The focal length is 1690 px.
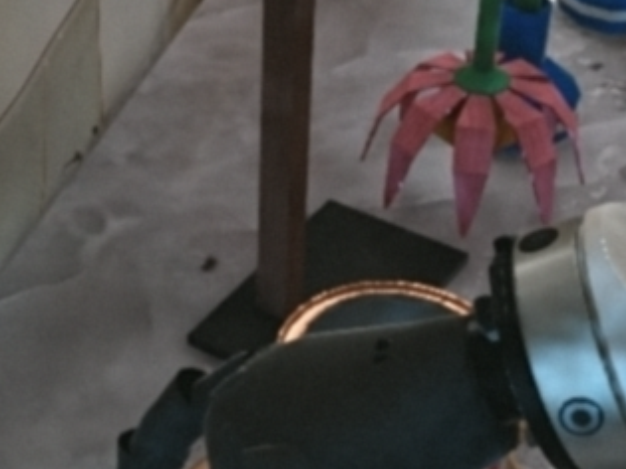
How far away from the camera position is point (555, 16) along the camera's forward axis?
129.5 cm

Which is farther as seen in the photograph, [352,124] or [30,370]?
[352,124]

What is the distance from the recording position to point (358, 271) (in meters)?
1.033

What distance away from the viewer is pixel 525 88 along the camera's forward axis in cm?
102.6

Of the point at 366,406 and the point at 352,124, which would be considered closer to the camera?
the point at 366,406

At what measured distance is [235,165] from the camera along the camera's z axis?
3.706ft

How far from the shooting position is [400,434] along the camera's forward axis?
1.718 ft

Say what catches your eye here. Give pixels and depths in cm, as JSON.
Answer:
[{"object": "lotus", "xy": [475, 92], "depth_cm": 101.5}, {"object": "stand", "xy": [350, 233], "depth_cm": 106.2}]

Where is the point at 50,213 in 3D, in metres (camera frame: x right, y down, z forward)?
(-0.169, -0.013, 1.081)

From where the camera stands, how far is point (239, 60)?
4.046 feet

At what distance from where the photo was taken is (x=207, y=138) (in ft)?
3.786

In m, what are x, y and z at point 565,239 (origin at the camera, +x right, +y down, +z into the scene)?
(0.075, 0.001, 0.517)

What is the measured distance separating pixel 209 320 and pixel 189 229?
0.327 ft

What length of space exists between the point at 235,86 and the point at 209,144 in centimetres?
7.4

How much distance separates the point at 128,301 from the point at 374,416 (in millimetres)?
506

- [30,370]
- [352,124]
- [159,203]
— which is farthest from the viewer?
[352,124]

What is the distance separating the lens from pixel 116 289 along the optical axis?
1024 mm

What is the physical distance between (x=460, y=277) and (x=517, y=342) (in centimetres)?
53.7
